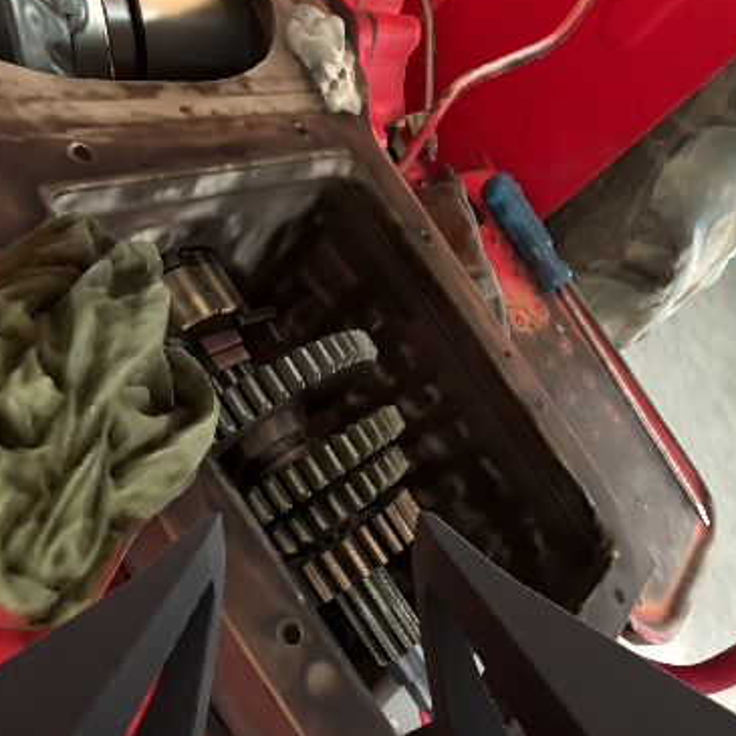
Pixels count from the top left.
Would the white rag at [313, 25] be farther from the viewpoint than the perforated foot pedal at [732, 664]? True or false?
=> False.
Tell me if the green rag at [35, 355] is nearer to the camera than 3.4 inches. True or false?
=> False.
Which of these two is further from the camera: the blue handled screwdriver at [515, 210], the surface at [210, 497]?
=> The blue handled screwdriver at [515, 210].
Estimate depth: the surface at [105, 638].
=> 2.3 inches.
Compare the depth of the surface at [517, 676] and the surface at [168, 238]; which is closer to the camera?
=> The surface at [517, 676].
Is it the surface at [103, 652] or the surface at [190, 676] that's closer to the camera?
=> The surface at [103, 652].
